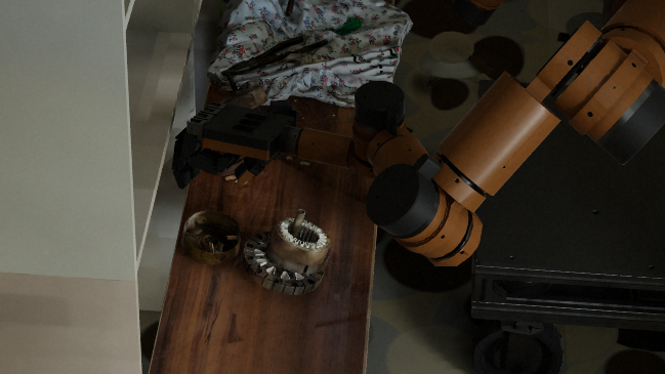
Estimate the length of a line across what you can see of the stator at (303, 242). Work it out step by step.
Real size ≈ 9.4 cm
Opposite edges: (272, 230), (326, 252)
Apparent size = sqrt((326 - 272)^2 + (252 - 230)^2) = 58 px
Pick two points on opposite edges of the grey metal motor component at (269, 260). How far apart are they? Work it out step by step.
Real size ≈ 13.8 cm
Opposite edges: (245, 244), (312, 290)
Apparent size = sqrt((312 - 245)^2 + (290 - 244)^2) = 81 px
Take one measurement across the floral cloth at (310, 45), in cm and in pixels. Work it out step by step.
Real size ≈ 35.1 cm
Opposite edges: (222, 16), (394, 73)
Apparent size = sqrt((394 - 222)^2 + (73 - 16)^2) = 181 px
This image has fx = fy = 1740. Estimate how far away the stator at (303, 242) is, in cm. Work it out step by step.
Distance from the camera = focal length * real size / apparent size = 1740 * 9.4 / 58 = 282.0 cm
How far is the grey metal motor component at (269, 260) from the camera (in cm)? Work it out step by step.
Distance from the camera = focal length * real size / apparent size = 1740 * 13.8 / 81 = 296.4 cm
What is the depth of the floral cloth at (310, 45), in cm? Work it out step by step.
Distance from the camera = focal length * real size / apparent size = 1740 * 35.1 / 181 = 337.4 cm
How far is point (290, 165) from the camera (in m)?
3.09
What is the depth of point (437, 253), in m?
2.50
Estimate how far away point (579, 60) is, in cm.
243.0
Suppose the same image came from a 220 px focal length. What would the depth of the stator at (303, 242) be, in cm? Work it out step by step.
Distance from the camera = focal length * real size / apparent size = 220 * 9.4 / 58 = 35.7 cm
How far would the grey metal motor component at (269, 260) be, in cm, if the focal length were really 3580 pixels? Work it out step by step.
Distance from the camera = focal length * real size / apparent size = 3580 * 13.8 / 81 = 609.9 cm
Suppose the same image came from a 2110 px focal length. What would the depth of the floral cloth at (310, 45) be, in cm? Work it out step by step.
Distance from the camera = focal length * real size / apparent size = 2110 * 35.1 / 181 = 409.2 cm
